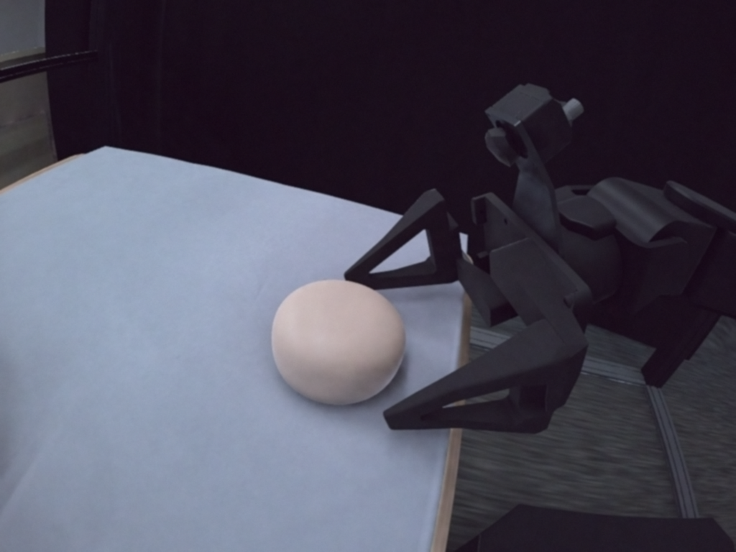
Tell me how far into the scene the point at [637, 269] sits, measured from the camera. Measure in cm. A rough figure will do. Number only. 16
What depth would a depth sensor at the camera report for the point at [627, 184], in cm? A rough figure will do. Number only. 20
Which is more close to camera, the point at [185, 272] or the point at [244, 520]? point at [244, 520]
Identify whichever of the point at [122, 207] and the point at [482, 545] lies farther from the camera. point at [482, 545]
